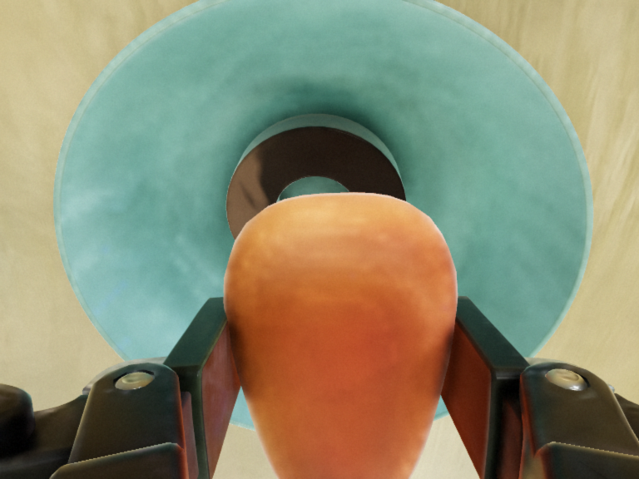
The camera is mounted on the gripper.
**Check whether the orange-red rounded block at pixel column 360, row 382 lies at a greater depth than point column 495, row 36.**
no

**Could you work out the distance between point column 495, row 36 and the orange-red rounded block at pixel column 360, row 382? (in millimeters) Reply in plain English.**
Straight-line distance, point column 495, row 36 to the orange-red rounded block at pixel column 360, row 382: 90 millimeters.

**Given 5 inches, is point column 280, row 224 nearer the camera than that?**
yes

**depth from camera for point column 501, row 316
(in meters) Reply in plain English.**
Point column 501, row 316 has a depth from the camera of 0.189 meters.

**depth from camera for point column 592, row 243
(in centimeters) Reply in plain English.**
The camera is separated from point column 592, row 243 by 22.6 centimeters.

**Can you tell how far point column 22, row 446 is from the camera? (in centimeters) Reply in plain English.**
Point column 22, row 446 has a depth from the camera of 6.1 centimeters.

